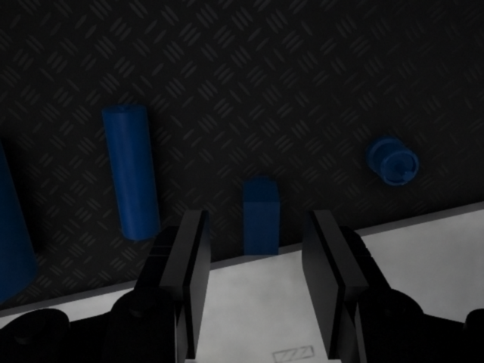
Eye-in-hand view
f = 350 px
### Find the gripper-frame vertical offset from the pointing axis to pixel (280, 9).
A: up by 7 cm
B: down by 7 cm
A: up by 7 cm

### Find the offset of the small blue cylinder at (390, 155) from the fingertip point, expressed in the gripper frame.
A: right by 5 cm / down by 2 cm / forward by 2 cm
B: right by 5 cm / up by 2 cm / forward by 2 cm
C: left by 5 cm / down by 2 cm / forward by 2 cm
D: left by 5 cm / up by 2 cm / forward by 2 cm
B: right by 5 cm / up by 2 cm / forward by 2 cm

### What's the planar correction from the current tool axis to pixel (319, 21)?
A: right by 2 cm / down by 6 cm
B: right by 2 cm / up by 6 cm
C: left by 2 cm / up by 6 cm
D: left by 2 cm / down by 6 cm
B: right by 2 cm / up by 6 cm

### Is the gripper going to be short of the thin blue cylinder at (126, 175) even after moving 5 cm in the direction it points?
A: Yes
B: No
B: No

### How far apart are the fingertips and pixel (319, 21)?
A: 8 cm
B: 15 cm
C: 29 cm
A: 8 cm

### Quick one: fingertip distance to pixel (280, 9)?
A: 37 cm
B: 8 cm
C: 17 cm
B: 8 cm

